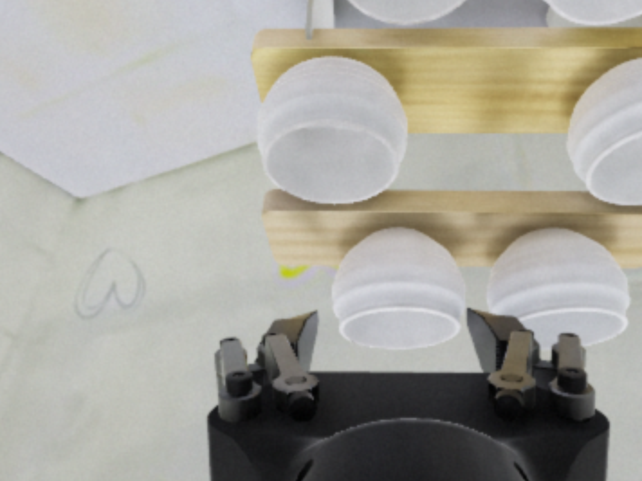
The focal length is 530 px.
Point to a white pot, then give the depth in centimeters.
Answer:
(406, 292), 21.3 centimeters

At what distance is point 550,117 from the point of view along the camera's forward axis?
23.8 cm

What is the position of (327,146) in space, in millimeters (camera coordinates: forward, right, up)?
(243, 4, 44)

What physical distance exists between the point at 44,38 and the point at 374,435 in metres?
0.408

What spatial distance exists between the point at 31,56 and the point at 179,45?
11.4 cm

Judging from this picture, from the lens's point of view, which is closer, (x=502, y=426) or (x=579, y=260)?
(x=502, y=426)

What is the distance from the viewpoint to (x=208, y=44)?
0.390 metres

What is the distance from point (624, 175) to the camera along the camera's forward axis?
0.735ft

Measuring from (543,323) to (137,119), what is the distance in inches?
14.57

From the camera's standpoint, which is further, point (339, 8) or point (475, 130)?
point (339, 8)

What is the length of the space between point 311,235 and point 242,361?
0.116 meters

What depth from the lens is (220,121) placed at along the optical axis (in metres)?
0.463

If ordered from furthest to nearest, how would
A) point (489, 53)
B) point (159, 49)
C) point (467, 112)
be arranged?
point (159, 49)
point (467, 112)
point (489, 53)

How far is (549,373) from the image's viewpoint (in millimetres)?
161

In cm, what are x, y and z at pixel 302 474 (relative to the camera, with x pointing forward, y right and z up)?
(10.2, -0.3, -4.4)

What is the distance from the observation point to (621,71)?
193 mm

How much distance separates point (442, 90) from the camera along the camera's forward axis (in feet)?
0.748

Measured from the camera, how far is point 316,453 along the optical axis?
0.330 feet
